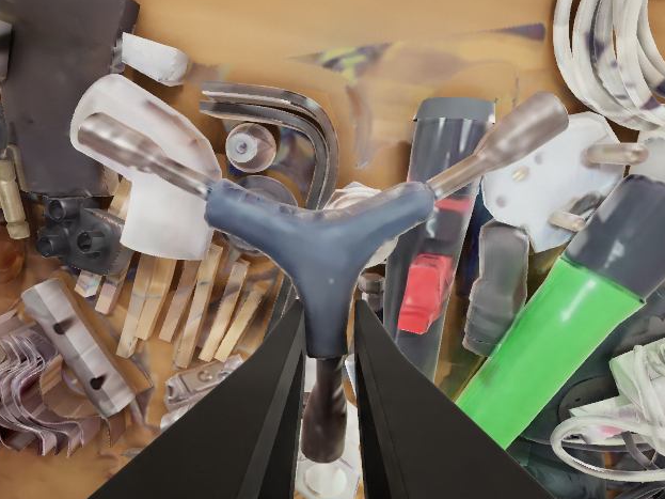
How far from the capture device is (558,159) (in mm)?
146

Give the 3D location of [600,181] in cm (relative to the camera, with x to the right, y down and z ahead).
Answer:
(10.8, -2.8, 14.7)

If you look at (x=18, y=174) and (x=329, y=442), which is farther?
(x=18, y=174)

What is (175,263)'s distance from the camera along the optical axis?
0.182 m

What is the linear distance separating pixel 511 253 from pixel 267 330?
0.369ft

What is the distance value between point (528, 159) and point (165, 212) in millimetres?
145

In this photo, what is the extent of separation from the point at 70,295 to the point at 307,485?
15.0 centimetres

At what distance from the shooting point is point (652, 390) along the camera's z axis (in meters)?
0.135

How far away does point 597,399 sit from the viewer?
6.45 inches

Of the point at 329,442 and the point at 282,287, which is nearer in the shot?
the point at 329,442

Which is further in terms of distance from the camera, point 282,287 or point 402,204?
point 282,287

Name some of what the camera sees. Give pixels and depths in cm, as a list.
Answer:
- dark grey fitting [495, 296]: 15.8 cm
- green flashlight [637, 205]: 12.9 cm
- grey metal bar [70, 345]: 17.7 cm
- dark grey plastic connector [80, 222]: 16.5 cm
- white charger cable [632, 408]: 14.8 cm

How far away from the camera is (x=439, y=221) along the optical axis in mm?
144

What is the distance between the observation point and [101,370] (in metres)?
0.183

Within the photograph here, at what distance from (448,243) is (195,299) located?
0.122 metres

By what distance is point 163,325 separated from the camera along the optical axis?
18.5cm

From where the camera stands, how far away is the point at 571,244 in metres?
0.150

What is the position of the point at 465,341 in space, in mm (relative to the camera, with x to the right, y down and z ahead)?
(63, 43, 171)
